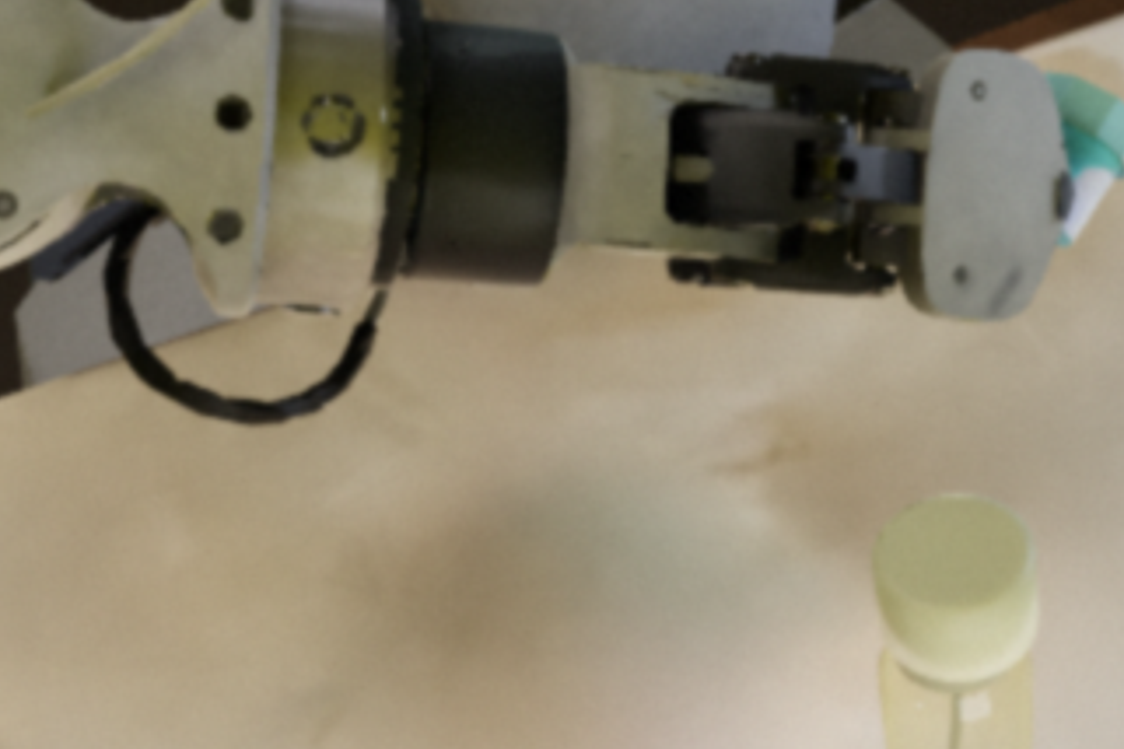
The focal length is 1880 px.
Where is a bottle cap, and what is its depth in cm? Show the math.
Position in the image: (933, 568)
Endpoints: (950, 494), (960, 681)
Size in the image = √((960 - 950)² + (681 - 494)²) = 187 px
Physical size ≈ 3.6 cm
Distance = focal length × physical size / size in the image = 1880 × 3.6 / 187 = 36.2 cm
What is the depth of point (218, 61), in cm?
36.6
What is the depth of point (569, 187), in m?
0.393
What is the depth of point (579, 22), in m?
0.687
